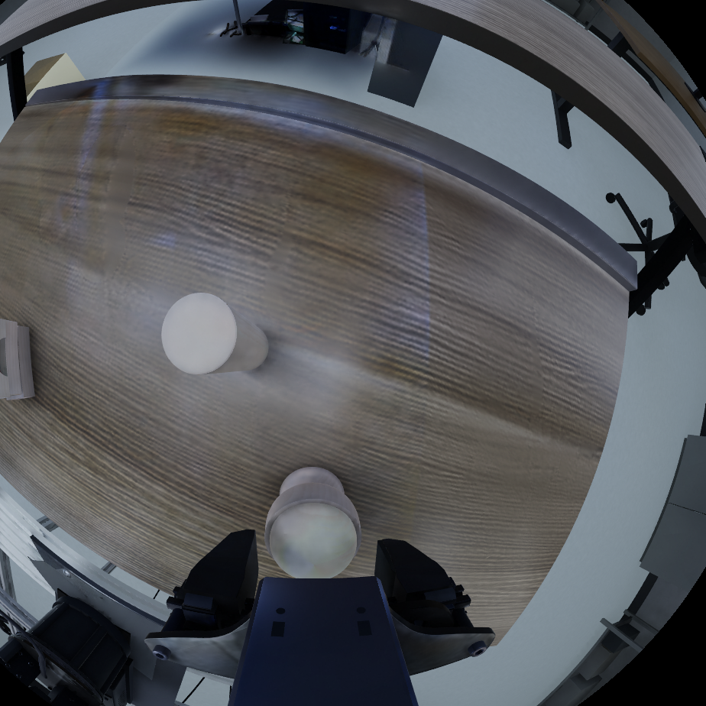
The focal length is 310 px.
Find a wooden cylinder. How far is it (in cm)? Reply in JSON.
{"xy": [199, 322], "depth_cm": 10.7}
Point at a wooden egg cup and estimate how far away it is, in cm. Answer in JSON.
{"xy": [314, 487], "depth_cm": 14.6}
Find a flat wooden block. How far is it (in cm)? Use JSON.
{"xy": [21, 338], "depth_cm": 18.3}
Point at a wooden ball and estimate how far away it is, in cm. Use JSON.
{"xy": [316, 545], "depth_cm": 11.2}
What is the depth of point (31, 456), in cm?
18.3
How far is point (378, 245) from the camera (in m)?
0.206
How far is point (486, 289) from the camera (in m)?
0.204
